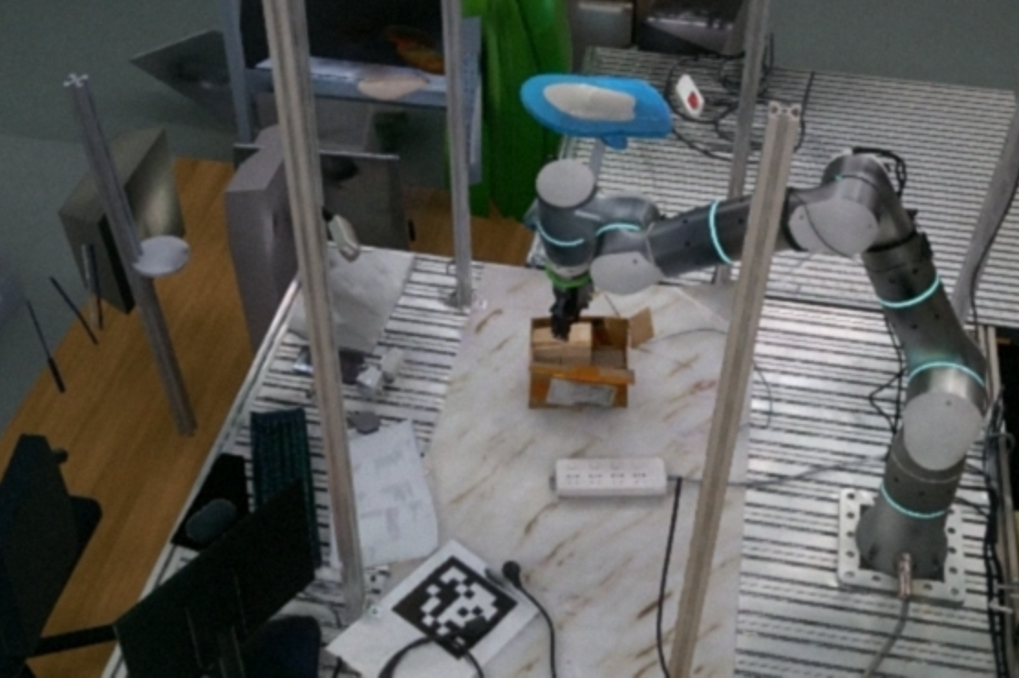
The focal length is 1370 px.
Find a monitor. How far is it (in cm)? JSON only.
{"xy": [203, 640], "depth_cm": 209.6}
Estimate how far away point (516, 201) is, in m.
4.270
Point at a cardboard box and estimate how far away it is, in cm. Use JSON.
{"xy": [580, 388], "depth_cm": 267.2}
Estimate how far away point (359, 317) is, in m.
2.901
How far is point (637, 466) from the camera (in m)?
2.570
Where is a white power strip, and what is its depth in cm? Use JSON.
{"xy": [575, 487], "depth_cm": 253.5}
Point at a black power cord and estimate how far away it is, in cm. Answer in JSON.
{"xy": [474, 624], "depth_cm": 232.2}
